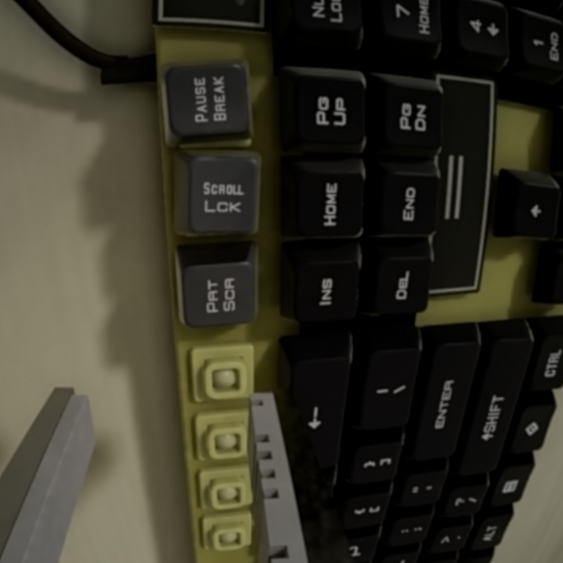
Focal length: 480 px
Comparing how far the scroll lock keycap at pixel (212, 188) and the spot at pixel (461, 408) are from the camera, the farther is the spot at pixel (461, 408).
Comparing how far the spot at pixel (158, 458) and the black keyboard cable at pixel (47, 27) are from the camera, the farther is the spot at pixel (158, 458).
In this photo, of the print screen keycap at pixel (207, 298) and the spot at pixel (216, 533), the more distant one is the spot at pixel (216, 533).
